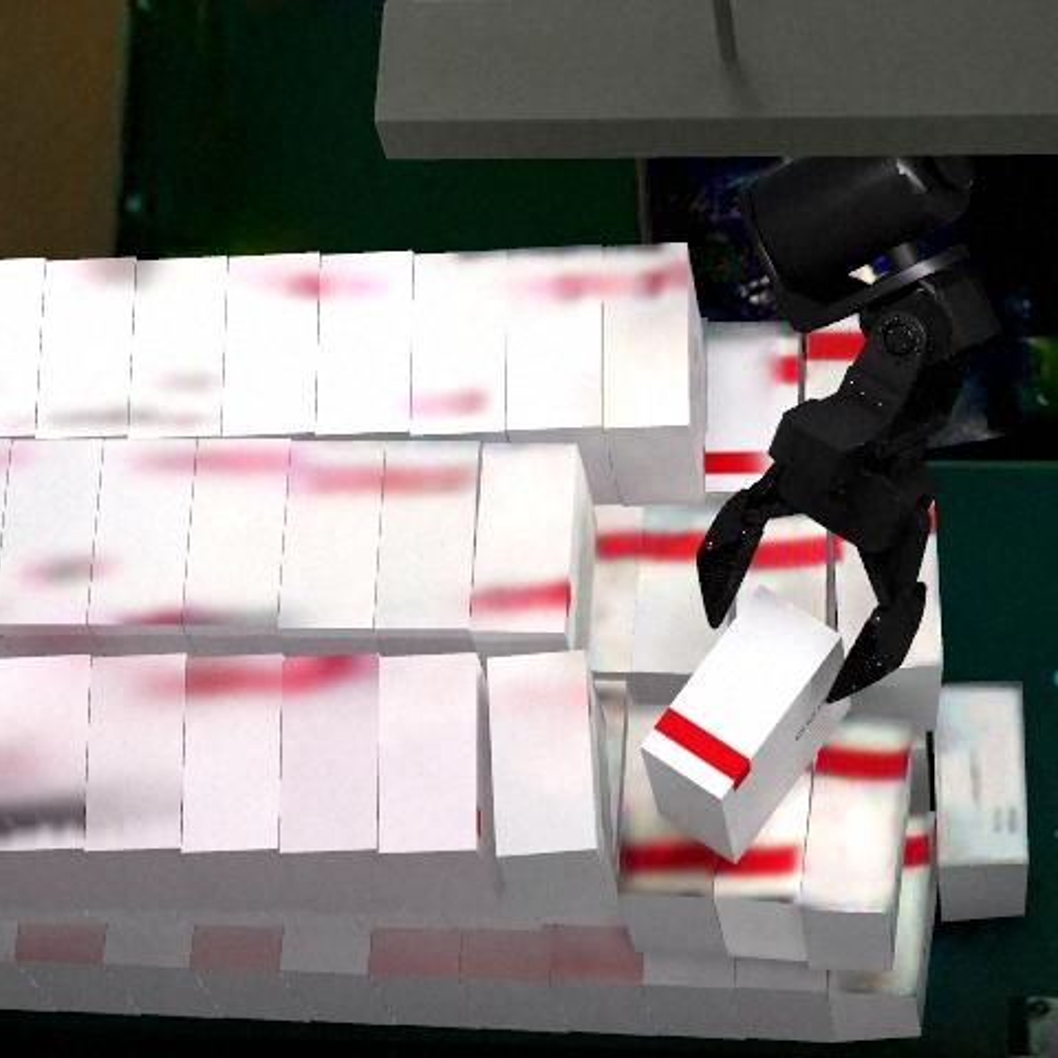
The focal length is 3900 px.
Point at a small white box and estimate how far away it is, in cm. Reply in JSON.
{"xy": [984, 836], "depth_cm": 263.4}
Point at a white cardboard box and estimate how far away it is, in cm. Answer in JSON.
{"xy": [737, 787], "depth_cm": 241.2}
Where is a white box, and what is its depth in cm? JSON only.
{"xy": [851, 818], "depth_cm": 251.6}
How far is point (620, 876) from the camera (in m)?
2.525
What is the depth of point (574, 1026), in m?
2.751
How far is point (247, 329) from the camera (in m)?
2.573
